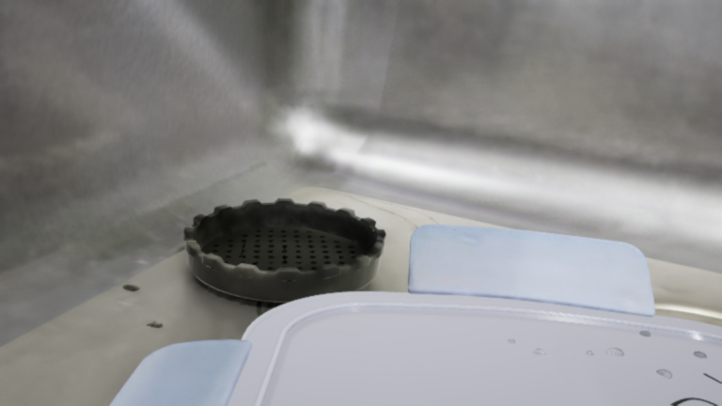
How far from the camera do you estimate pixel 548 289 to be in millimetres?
235

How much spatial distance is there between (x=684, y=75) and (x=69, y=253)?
274 millimetres

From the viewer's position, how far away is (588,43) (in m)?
0.350

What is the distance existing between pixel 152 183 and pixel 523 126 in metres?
0.184

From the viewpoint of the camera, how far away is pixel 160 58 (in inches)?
12.20

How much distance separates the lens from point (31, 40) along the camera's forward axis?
0.243m

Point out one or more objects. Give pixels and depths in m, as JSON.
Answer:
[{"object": "round strainer", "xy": [293, 236], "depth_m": 0.299}]

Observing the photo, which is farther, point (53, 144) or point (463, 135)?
point (463, 135)

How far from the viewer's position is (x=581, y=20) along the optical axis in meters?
0.348

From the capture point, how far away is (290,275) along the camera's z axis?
24.1cm

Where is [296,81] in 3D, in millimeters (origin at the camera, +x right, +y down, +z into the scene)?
(-35, -66, 401)

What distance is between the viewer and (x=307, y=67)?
40.0 centimetres

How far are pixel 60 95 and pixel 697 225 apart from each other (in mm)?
279

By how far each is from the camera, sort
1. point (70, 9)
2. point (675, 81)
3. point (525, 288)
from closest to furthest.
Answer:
1. point (525, 288)
2. point (70, 9)
3. point (675, 81)

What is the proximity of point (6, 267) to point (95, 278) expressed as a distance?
28 mm

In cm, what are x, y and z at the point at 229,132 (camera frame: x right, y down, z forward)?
(-6.6, -3.5, 37.0)

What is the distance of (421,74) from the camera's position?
0.385m

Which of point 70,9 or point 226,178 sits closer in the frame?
point 70,9
